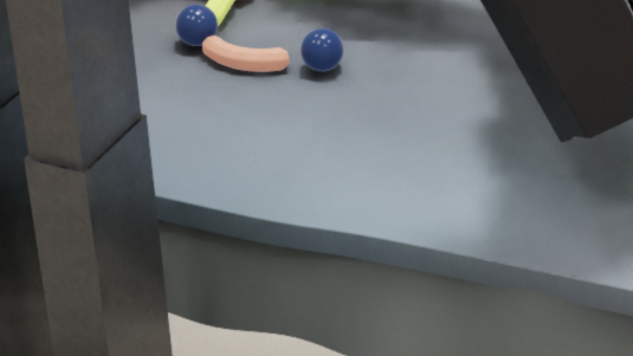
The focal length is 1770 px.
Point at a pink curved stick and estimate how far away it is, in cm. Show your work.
Location: (224, 53)
Opposite edges: (202, 48), (288, 64)
Size in pixels = sqrt((288 - 202)^2 + (64 - 48)^2) = 87 px
True size ≈ 7.6 cm
Depth = focal length * true size / size in pixels = 1770 * 7.6 / 87 = 154.6 cm
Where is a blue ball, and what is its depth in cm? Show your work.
Location: (315, 44)
Opposite edges: (300, 49), (344, 49)
Size in pixels = 344 - 300 = 44 px
True size ≈ 3.5 cm
Depth = focal length * true size / size in pixels = 1770 * 3.5 / 44 = 140.8 cm
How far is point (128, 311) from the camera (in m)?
1.193
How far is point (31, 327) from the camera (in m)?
1.264
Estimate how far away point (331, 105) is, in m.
1.399
